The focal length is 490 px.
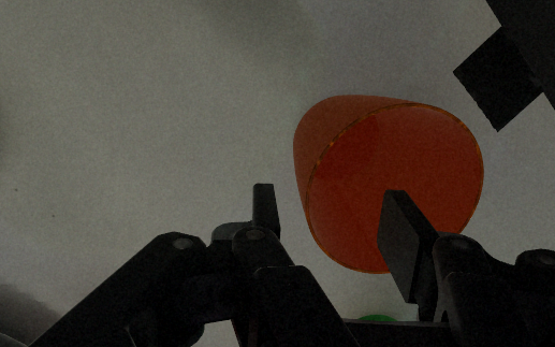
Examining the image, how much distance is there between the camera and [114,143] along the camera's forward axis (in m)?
0.259

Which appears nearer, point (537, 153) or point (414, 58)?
point (414, 58)

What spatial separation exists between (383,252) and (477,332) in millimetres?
80

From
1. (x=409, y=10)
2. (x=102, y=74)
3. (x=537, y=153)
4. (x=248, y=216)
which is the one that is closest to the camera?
(x=102, y=74)

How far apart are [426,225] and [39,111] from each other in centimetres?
19.8

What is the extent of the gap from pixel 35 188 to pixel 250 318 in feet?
0.646

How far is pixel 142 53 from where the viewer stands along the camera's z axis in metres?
0.246

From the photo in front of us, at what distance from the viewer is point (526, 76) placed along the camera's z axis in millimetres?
297

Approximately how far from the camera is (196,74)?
25.6cm

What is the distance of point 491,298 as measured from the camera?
0.100 m

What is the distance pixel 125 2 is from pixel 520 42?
1.117 m

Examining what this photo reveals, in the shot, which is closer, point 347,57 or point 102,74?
point 102,74

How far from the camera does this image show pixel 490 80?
0.959 feet

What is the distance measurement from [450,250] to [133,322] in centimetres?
7.8

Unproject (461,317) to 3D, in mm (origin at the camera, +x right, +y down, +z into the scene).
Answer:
(34, 27, 94)

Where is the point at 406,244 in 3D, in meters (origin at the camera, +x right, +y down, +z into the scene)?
(0.037, 0.021, 0.147)

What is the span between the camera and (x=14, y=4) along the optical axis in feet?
0.741

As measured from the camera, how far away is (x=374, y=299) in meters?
0.333

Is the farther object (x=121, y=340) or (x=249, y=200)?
(x=249, y=200)

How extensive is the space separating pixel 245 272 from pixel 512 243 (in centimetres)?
28.0

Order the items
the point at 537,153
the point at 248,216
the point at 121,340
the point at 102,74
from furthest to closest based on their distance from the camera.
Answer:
the point at 537,153 → the point at 248,216 → the point at 102,74 → the point at 121,340

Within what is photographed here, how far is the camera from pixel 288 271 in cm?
10.2

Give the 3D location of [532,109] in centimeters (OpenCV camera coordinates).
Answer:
(14.9, -3.7, 30.5)
